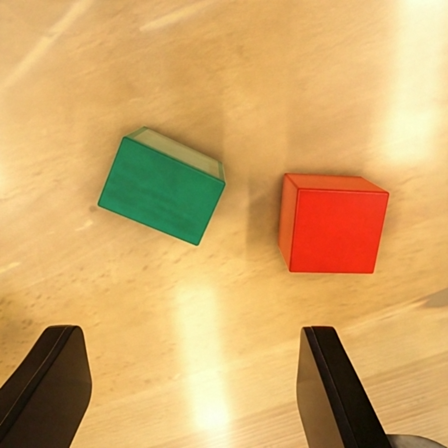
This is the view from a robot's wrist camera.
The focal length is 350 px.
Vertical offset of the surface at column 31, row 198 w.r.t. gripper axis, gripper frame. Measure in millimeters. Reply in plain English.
Moving 14 millimetres up aligns it.
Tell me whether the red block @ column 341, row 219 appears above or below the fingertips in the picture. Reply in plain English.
In the picture, the red block @ column 341, row 219 is above the fingertips.
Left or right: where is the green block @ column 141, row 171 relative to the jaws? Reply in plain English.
It's left for the green block @ column 141, row 171.
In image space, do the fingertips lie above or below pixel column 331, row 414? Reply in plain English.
The fingertips appear above pixel column 331, row 414 in the image.
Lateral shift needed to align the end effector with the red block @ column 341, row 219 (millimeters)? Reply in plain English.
55 millimetres to the right, more or less.
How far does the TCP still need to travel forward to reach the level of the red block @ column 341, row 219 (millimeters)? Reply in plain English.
That'd be 61 millimetres.
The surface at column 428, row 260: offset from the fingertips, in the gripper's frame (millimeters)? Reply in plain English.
You'd move 113 millimetres to the right, 22 millimetres down and 92 millimetres forward.
